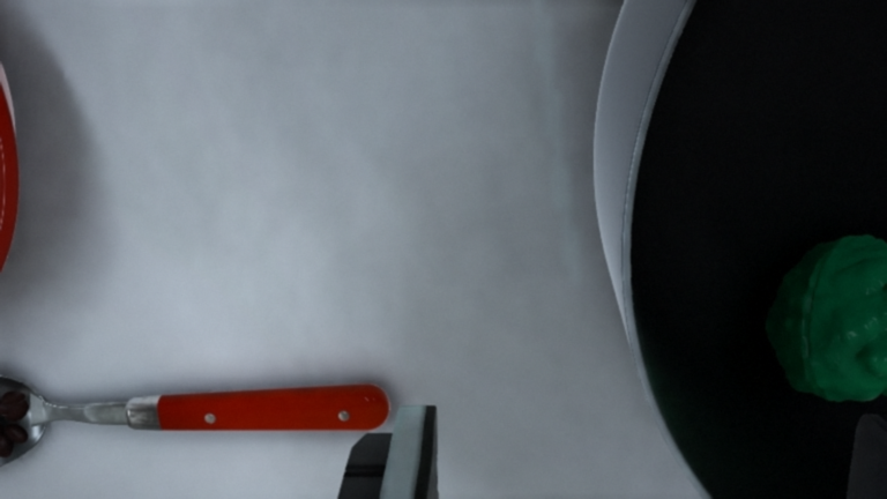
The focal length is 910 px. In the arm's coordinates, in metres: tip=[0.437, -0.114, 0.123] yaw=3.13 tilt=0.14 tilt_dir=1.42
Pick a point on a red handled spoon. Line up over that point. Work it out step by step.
Red handled spoon: pixel (355, 399)
Where the gripper would land: (567, 180)
Offset right in the image: about -0.073 m
Offset up in the image: about -0.083 m
Image right, in the arm's axes = (cos(yaw), sin(yaw)) = (cos(3.13), sin(3.13)) = (-1.000, 0.012)
Image up, in the arm's axes = (-sin(yaw), cos(yaw)) = (-0.012, -1.000)
Move = offset right * image right + offset up * image up = -0.073 * (-1.000, 0.012) + (-0.083) * (-0.012, -1.000) = (0.074, 0.082) m
Target = tip + move = (0.437, -0.114) + (0.074, 0.082) = (0.511, -0.032) m
Length of the move = sqrt(0.074^2 + 0.082^2) = 0.110 m
Lined up to begin with (within 0.02 m)? 0.110 >= 0.02, so no
